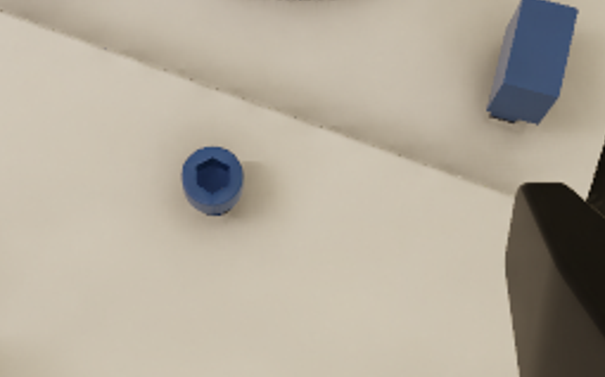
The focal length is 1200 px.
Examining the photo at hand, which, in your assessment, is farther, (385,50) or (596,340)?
(385,50)

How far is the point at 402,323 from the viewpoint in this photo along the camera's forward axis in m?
0.25

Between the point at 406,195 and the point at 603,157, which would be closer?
the point at 406,195

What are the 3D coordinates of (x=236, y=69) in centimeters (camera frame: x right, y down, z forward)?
(-1.6, -2.8, 28.0)

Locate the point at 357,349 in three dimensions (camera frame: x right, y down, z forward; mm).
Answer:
(11, 33, 250)

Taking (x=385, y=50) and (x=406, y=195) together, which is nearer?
(x=406, y=195)

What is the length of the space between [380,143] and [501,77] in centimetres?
3.3

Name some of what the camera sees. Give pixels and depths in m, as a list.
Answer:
- blue peg (520,65): 0.255 m
- small blue cylinder (209,171): 0.249 m

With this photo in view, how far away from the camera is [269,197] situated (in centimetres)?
25.8

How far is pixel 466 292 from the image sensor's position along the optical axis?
25.5 centimetres

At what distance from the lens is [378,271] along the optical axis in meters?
0.26

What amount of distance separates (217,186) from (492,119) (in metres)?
0.07

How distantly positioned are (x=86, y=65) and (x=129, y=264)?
0.05m

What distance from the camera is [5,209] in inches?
10.02

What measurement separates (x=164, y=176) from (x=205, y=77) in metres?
0.03

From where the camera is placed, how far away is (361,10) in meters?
0.28

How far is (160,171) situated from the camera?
10.17 inches

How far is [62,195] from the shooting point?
25.6 cm
